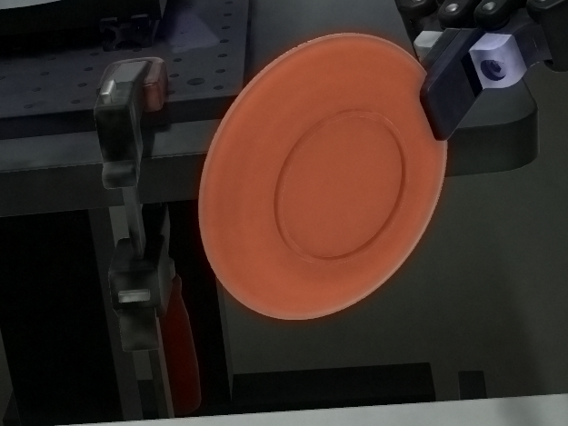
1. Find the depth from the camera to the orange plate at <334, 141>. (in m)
0.404 m.
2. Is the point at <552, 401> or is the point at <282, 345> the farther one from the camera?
The point at <282, 345>.
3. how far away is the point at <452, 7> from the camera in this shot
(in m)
0.445 m.
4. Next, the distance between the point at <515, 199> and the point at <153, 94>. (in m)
1.646 m.
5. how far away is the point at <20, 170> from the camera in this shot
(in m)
0.625 m.
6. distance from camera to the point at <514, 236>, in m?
2.101 m.
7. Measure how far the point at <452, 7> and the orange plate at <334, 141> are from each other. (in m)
0.077 m.
